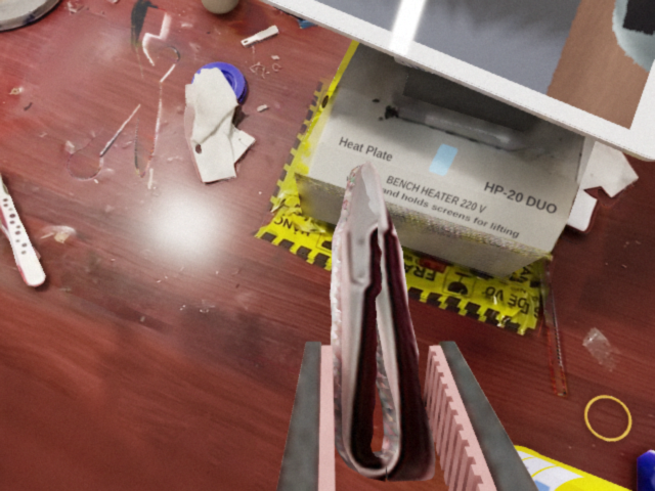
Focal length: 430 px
- Compute the distance from the fingertips to the white cloth at (x=210, y=107).
[A] 19 cm [B] 32 cm
- B
- The long white strip: nearer than 27 cm to the end effector's fingertips?
[A] Yes [B] No
- B
